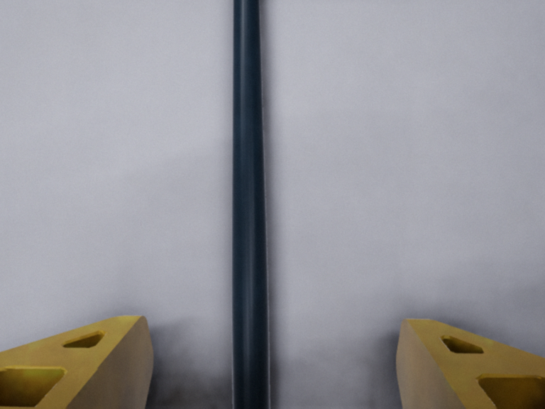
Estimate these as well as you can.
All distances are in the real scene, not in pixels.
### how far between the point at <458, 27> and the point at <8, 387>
9.9 cm.

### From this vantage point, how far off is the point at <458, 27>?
9.4 cm.

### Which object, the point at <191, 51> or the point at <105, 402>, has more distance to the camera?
The point at <191, 51>.

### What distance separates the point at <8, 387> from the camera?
7.4 cm.

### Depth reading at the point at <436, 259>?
9.9 cm.

